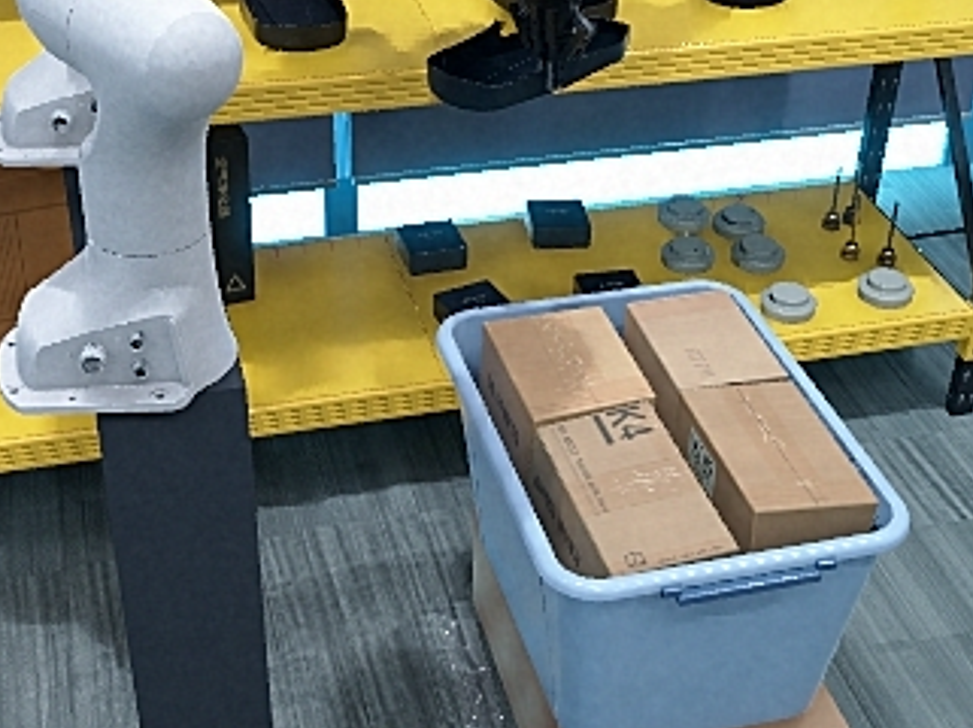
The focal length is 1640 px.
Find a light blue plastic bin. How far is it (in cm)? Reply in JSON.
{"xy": [744, 626], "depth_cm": 190.7}
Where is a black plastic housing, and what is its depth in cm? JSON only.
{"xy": [459, 77], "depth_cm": 208.1}
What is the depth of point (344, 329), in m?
2.722
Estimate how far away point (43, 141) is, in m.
1.895
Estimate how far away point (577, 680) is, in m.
1.916
